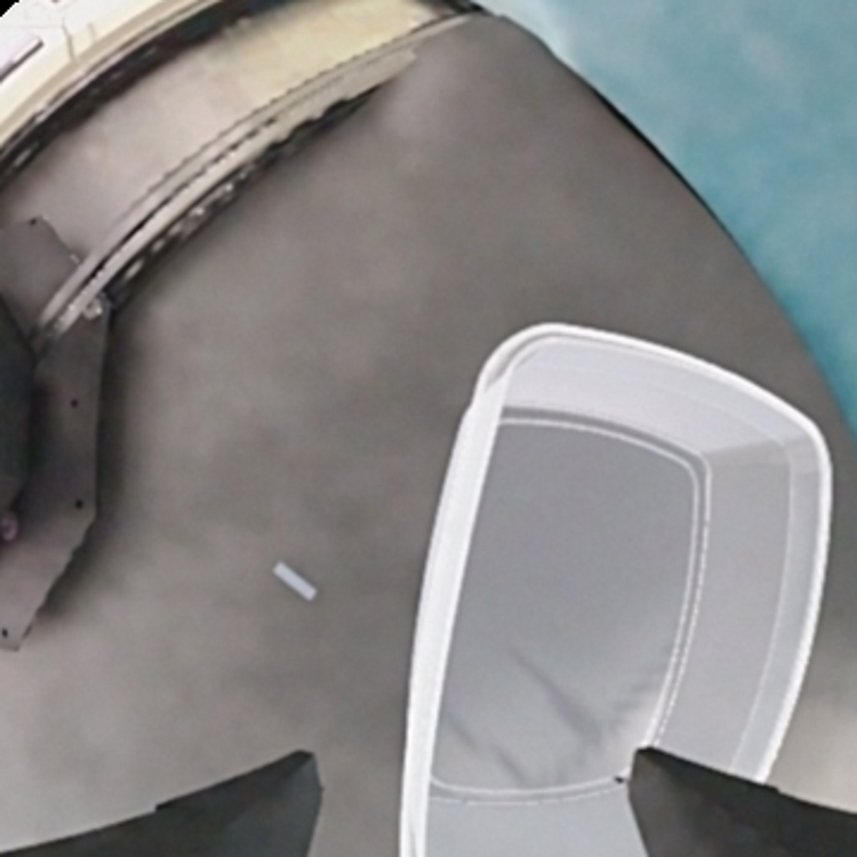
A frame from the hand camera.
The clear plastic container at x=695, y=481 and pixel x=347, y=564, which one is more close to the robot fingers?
pixel x=347, y=564

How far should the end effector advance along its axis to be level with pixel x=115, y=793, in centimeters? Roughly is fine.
9 centimetres

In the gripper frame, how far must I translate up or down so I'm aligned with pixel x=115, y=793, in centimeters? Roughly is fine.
down by 9 centimetres

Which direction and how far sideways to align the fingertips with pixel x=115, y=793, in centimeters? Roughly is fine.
left by 18 centimetres

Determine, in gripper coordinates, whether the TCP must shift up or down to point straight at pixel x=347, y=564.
up

